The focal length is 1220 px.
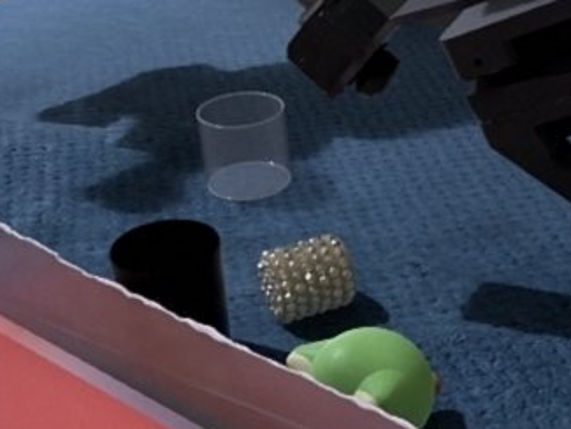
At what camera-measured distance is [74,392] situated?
40.0cm

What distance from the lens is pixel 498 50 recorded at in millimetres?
330

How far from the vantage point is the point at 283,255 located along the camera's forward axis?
1.383 ft

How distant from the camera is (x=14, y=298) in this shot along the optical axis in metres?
0.436

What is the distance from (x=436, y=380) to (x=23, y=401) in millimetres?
134

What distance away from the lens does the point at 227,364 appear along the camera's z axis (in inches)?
14.01

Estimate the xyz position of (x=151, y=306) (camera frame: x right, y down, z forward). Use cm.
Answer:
(-4.1, 2.8, 37.5)

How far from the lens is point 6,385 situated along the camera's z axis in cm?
40.8

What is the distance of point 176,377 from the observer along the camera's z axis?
0.378 meters

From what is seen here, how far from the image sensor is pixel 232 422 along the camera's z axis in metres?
0.364

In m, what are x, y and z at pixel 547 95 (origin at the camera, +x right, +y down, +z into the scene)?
(0.072, -0.033, 0.334)

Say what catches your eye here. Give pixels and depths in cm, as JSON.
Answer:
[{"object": "studded cylinder", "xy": [285, 276], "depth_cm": 41.5}, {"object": "clear container", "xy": [257, 141], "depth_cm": 50.3}]
